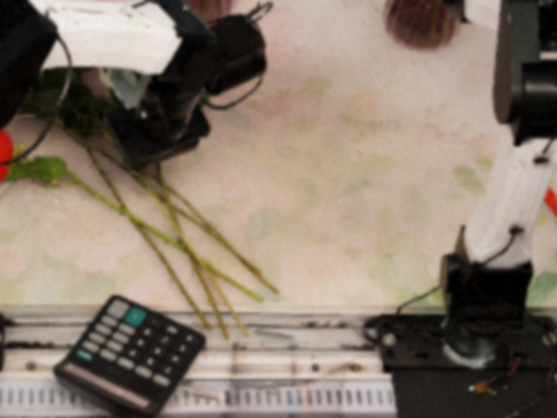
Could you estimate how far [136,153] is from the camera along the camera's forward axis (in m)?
1.811

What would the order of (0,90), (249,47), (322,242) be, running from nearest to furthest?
(0,90) < (249,47) < (322,242)

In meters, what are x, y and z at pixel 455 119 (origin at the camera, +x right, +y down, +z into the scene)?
(0.219, -0.110, 2.109)

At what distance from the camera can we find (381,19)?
2206mm

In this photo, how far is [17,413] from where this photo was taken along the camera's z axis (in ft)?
5.774

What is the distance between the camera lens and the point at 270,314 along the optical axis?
1.885m

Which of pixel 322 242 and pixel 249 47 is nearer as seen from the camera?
pixel 249 47

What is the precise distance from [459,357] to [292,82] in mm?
451

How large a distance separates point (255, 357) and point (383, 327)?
149mm

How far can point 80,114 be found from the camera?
2008 millimetres

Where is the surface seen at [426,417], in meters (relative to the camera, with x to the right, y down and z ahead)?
(0.158, 0.223, 1.818)

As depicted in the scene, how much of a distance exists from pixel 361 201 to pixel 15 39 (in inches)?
24.56

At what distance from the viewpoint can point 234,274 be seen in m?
1.916

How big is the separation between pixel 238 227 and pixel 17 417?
0.362 meters

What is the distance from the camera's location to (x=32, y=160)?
76.91 inches

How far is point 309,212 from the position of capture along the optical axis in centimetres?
198.5

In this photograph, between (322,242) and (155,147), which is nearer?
(155,147)

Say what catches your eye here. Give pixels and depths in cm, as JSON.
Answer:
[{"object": "calculator", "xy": [114, 370], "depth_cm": 178.0}, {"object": "red rose", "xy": [19, 171], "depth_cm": 193.8}]
